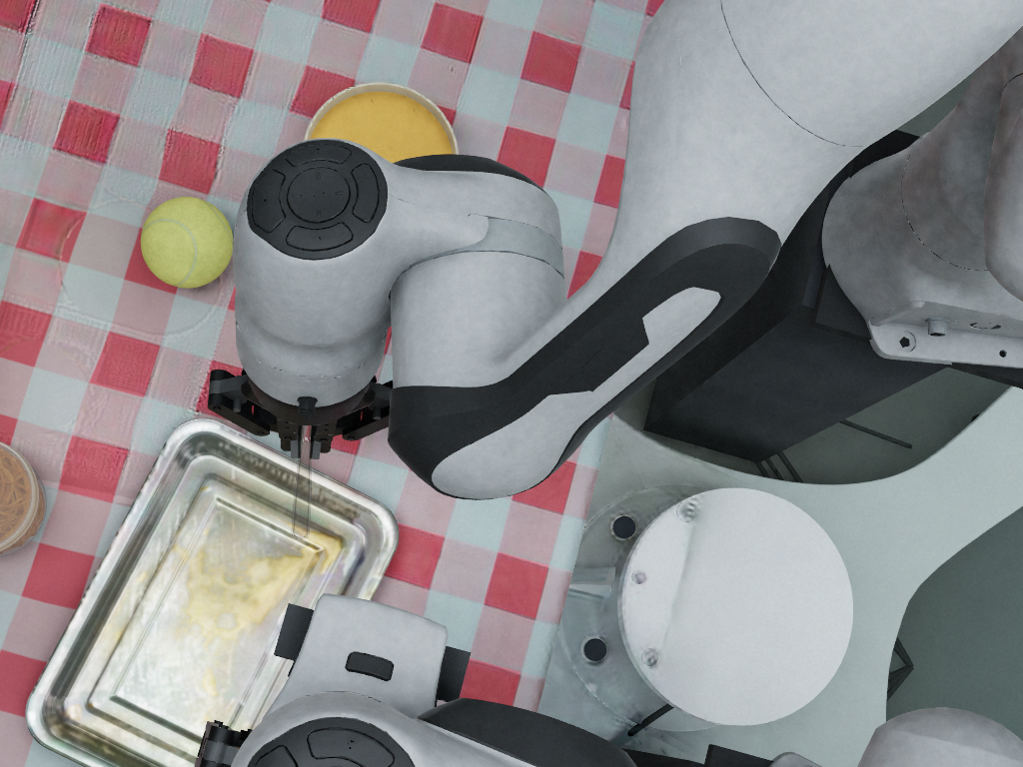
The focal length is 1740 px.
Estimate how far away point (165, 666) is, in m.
1.251
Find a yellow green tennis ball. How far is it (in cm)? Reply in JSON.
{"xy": [169, 235], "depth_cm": 124.2}
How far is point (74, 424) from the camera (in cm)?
127.5
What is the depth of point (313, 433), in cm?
115.5
